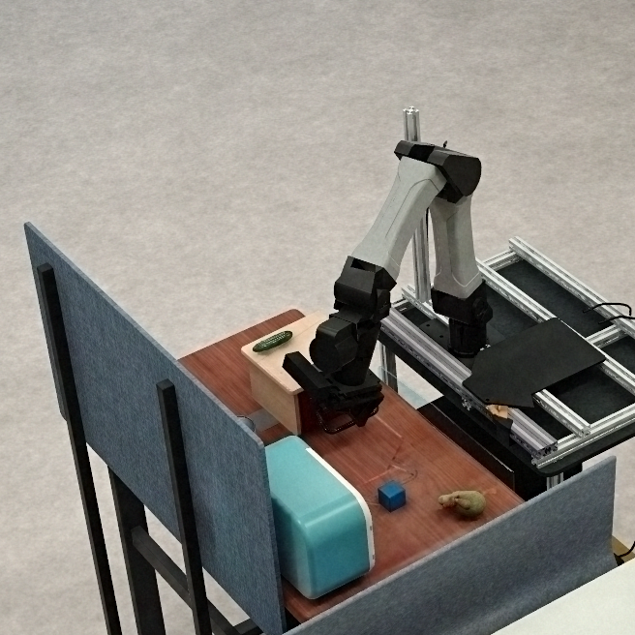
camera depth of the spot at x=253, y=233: 5.09 meters.
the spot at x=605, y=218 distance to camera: 5.03 meters.
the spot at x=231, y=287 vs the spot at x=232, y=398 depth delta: 1.45 meters.
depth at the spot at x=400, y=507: 3.21 meters.
